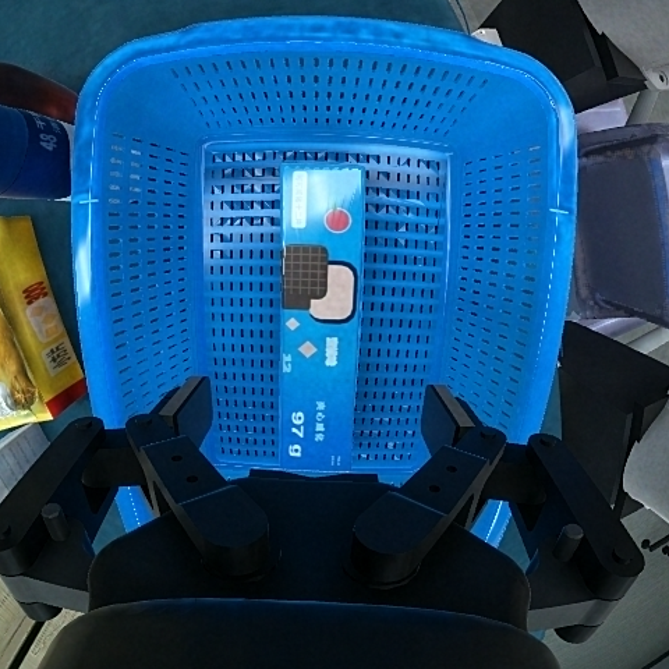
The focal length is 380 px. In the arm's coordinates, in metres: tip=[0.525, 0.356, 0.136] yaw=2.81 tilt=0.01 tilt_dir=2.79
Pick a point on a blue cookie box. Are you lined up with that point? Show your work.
Blue cookie box: at (318, 442)
Spot straight below the gripper: (319, 336)
Offset right in the picture ≈ 0.002 m
Offset up in the picture ≈ -0.079 m
Picture right, in the arm's axes = (cos(yaw), sin(yaw)) = (cos(2.81), sin(2.81)) = (-0.946, 0.326)
Picture up, in the arm's axes = (-sin(yaw), cos(yaw)) = (-0.326, -0.946)
Move = offset right · picture right + offset up · picture up = 0.002 · (-0.946, 0.326) + (-0.079) · (-0.326, -0.946) = (0.024, 0.075) m
Target = tip + move = (0.525, 0.356) + (0.024, 0.075) = (0.549, 0.431) m
Length of the move = √(0.024² + 0.075²) = 0.079 m
Lined up (within 0.02 m)? 0.079 ≥ 0.02, so no
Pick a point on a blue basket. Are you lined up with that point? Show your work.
Blue basket: at (166, 113)
Spot straight below the gripper: (319, 336)
Offset right in the picture ≈ -0.101 m
Offset up in the picture ≈ 0.145 m
Picture right, in the arm's axes = (cos(yaw), sin(yaw)) = (cos(2.81), sin(2.81)) = (-0.946, 0.326)
Picture up, in the arm's axes = (-sin(yaw), cos(yaw)) = (-0.326, -0.946)
Move = offset right · picture right + offset up · picture up = -0.101 · (-0.946, 0.326) + 0.145 · (-0.326, -0.946) = (0.048, -0.170) m
Target = tip + move = (0.525, 0.356) + (0.048, -0.170) = (0.573, 0.186) m
Length of the move = √(0.048² + (-0.170)²) = 0.177 m
Lined up (within 0.02 m)? 0.177 ≥ 0.02, so no
